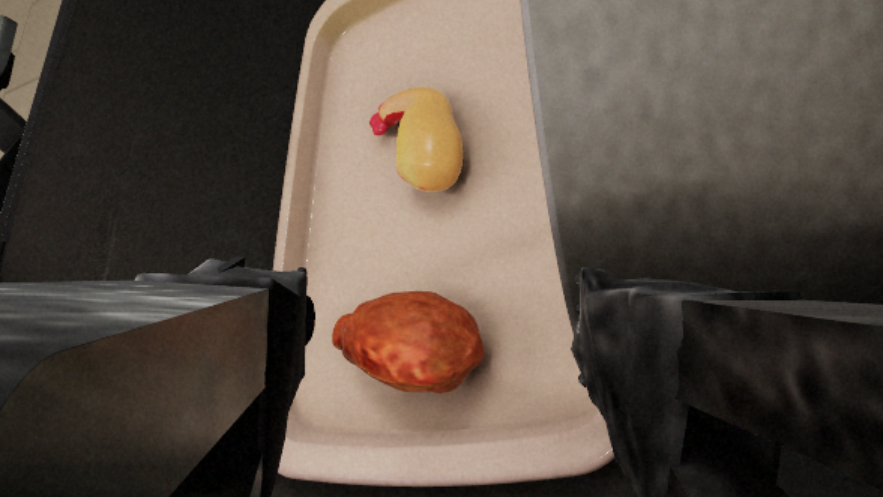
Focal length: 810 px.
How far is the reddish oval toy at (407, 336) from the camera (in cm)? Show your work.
True size ≈ 3.2 cm
Edge pixels: (407, 291), (407, 391)
Apparent size = 391 - 291 = 100 px
Distance from the camera = focal length · true size / apparent size = 810 · 3.2 / 100 = 25.9 cm
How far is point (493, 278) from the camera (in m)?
0.28
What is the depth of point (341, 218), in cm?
33.7
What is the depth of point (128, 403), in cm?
3.4
